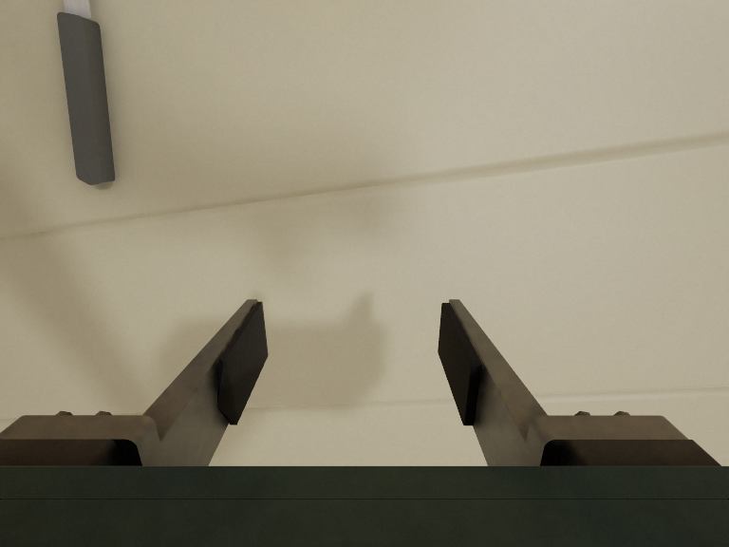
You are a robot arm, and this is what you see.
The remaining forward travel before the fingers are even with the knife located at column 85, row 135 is 119 millimetres.
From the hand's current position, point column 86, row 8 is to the left.
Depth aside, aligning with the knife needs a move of 175 millimetres left and 73 millimetres up.
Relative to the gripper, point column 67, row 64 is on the left.
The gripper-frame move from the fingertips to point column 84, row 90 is 167 millimetres left, 99 millimetres up and 118 millimetres forward.
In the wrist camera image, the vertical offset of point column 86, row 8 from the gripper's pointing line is 142 millimetres up.
